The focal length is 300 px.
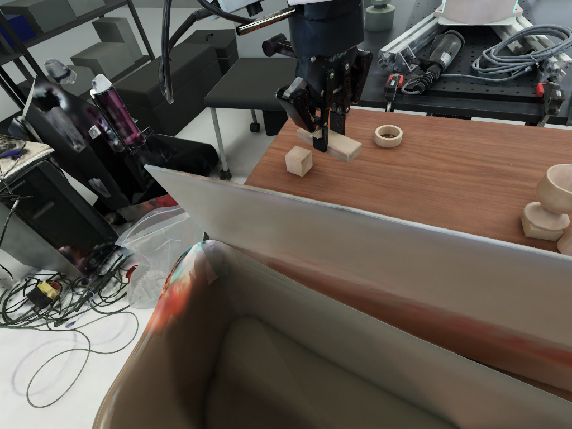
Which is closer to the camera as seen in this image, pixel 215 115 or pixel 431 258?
pixel 431 258

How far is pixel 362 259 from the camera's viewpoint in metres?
0.241

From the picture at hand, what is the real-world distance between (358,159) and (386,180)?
60 mm

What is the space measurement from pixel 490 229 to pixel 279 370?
31.6cm

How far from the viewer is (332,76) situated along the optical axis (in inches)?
12.70

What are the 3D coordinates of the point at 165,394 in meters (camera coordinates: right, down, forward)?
(-0.129, 0.192, 0.322)

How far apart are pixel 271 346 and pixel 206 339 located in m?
0.091

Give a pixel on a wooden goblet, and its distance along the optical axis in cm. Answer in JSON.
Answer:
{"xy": [558, 206], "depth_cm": 29.6}

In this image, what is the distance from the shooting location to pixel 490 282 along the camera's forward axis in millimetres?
198

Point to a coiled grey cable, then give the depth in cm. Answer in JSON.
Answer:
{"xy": [563, 30], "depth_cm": 56.9}

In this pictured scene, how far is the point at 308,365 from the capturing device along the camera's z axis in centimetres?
40.3

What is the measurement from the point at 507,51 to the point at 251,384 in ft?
2.780

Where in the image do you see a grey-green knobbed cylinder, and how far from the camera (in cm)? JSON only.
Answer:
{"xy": [383, 15], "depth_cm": 83.9}

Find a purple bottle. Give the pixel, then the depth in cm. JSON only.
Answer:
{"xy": [100, 93], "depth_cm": 94.9}

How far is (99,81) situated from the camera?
917 mm

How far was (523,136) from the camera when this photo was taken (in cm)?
45.4

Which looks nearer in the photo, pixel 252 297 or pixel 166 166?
pixel 252 297

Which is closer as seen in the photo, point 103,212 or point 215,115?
point 215,115

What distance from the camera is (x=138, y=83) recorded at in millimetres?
1770

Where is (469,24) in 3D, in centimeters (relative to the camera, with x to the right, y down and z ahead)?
(41.9, -43.4, 69.0)

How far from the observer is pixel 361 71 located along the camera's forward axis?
1.197 ft
